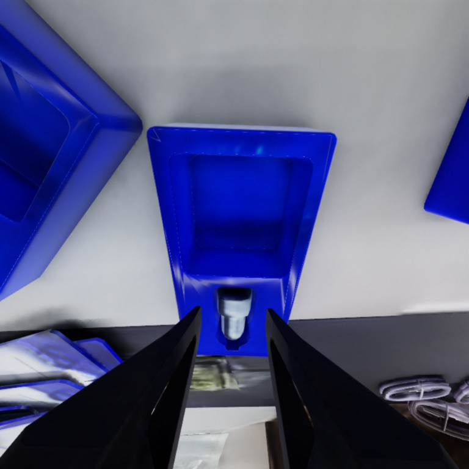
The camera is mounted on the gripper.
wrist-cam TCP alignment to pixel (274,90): Right 2.0 centimetres / up 12.1 centimetres.
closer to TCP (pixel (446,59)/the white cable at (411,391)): Pixel (446,59).
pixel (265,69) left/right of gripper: Right.
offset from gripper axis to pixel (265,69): Right 1.5 centimetres / up 12.8 centimetres.
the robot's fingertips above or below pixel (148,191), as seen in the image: Below.
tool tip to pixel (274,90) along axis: 2.0 centimetres.
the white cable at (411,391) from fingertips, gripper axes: Right 22.3 centimetres / down 18.0 centimetres / forward 6.7 centimetres.
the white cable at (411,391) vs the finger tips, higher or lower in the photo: Lower.
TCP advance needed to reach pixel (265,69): 1.9 centimetres.
